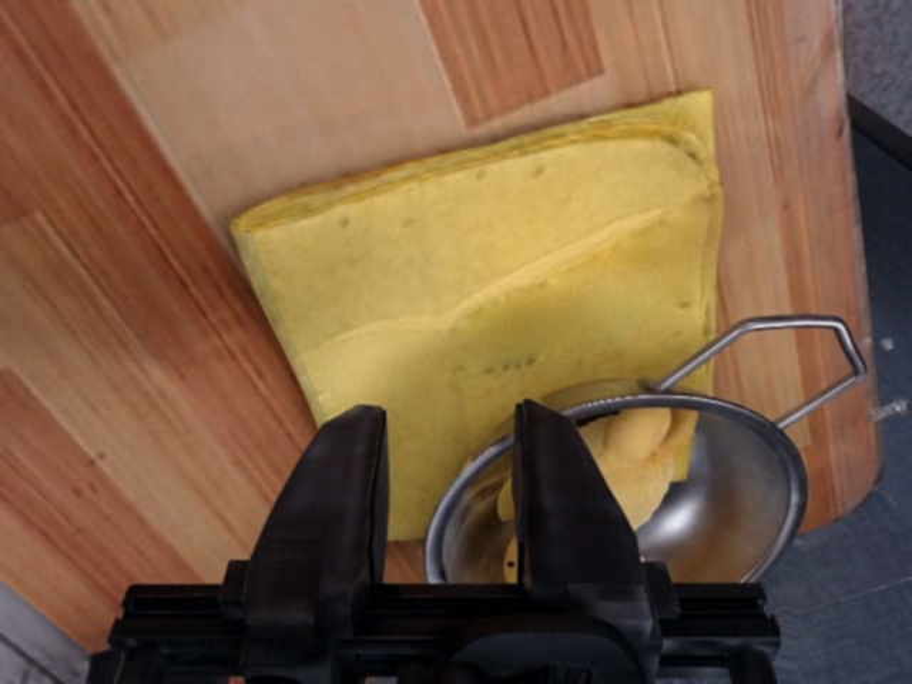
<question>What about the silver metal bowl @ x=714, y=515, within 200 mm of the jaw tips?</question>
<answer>Yes</answer>
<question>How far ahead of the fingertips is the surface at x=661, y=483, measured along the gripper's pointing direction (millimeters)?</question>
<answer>About 29 mm</answer>
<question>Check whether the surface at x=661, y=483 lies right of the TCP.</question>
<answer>Yes</answer>
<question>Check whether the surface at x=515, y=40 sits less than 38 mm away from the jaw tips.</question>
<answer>No</answer>
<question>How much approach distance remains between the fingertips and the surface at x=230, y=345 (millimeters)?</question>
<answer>About 42 mm</answer>
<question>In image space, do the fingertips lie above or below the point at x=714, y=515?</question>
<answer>Above</answer>
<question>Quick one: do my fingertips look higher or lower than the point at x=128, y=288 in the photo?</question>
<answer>Lower</answer>
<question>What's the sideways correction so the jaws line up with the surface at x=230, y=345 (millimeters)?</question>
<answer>Left by 54 mm</answer>
